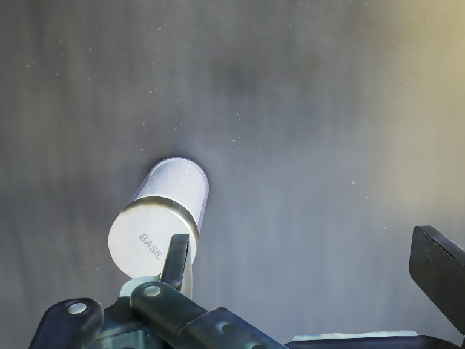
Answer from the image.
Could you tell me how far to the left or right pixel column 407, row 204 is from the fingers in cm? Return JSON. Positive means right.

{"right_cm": 10.5}

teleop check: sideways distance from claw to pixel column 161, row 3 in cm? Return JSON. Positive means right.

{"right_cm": -6.5}

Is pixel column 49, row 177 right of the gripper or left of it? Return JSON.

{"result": "left"}

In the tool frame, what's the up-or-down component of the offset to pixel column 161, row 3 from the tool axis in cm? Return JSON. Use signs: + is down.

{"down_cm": -10.1}

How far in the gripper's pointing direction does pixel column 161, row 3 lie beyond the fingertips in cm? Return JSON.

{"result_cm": 12.3}

